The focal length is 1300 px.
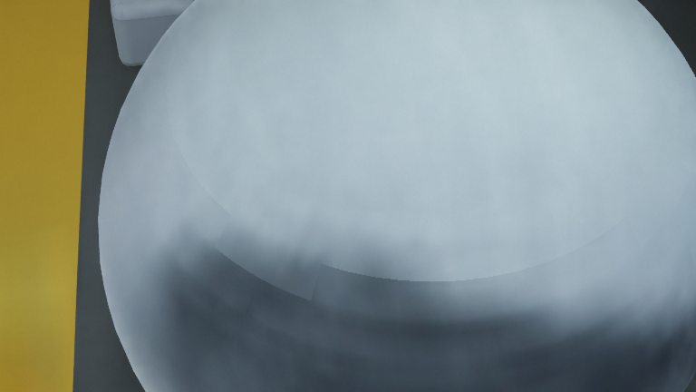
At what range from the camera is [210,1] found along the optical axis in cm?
30.8

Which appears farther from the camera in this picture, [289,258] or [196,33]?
[196,33]

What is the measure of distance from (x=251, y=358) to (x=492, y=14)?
0.295 ft

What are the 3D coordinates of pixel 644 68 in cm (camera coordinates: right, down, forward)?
(6.6, -2.8, 29.0)

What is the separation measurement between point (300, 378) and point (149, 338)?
4.4cm

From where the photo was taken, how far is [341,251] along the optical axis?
26.5 cm

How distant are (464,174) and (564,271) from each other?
0.03 m

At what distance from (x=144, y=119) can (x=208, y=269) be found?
0.04 meters

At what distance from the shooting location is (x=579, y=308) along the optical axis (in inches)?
10.65

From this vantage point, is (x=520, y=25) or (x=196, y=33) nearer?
(x=520, y=25)

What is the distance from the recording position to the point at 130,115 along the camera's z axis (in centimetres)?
30.9

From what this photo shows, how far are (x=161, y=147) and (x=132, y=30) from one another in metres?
0.20

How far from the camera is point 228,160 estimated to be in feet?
0.90

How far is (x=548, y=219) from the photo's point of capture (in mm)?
266

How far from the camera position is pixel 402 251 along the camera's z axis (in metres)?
0.26

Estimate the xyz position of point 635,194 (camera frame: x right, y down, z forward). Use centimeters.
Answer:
(6.1, 0.0, 27.6)

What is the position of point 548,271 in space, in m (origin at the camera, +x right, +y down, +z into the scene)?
(0.041, 0.016, 0.267)

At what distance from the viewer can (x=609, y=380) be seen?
28.1 cm

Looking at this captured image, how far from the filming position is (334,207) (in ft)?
0.87

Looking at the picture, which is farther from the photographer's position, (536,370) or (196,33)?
(196,33)

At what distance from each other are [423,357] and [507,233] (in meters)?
0.03
